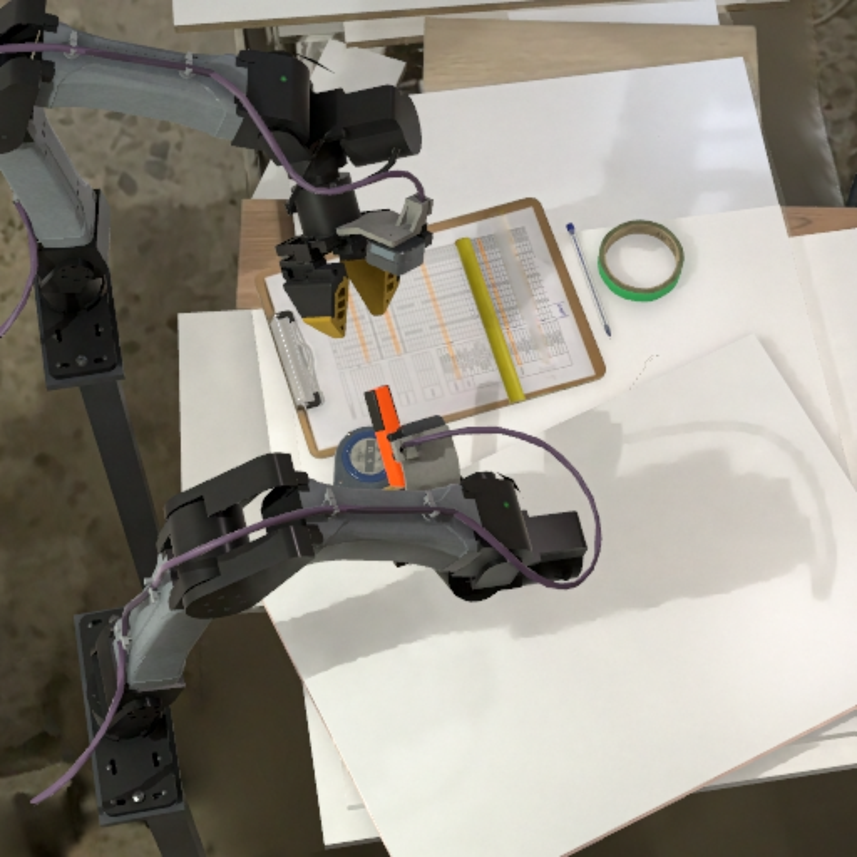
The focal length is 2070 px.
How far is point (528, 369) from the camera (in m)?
2.15
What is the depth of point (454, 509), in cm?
170.5
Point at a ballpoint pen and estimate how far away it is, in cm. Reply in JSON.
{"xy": [574, 245], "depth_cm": 220.7}
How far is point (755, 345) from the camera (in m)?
2.14
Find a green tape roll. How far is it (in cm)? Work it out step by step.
Position in the image: (623, 230)
Opposite edges: (599, 250), (681, 270)
Apparent size = sqrt((681 - 599)**2 + (270 - 250)**2) = 84 px
Actual size ~ 8.8 cm
Distance from the camera = focal length * actual size / apparent size = 2070 * 8.8 / 84 = 216.9 cm
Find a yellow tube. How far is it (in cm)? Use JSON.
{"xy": [466, 251], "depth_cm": 220.2}
